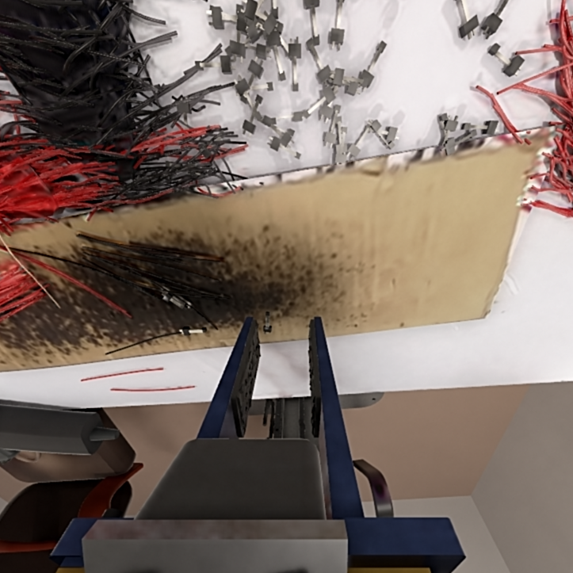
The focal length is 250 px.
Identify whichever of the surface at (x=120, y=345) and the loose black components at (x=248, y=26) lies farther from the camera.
the surface at (x=120, y=345)
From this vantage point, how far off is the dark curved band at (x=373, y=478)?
715 mm
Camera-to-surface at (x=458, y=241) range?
149 mm
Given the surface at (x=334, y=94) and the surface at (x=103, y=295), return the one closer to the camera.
the surface at (x=334, y=94)
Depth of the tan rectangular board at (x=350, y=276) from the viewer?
162 mm
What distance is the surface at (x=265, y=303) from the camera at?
175 mm
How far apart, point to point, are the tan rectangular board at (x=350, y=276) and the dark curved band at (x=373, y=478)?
844 mm
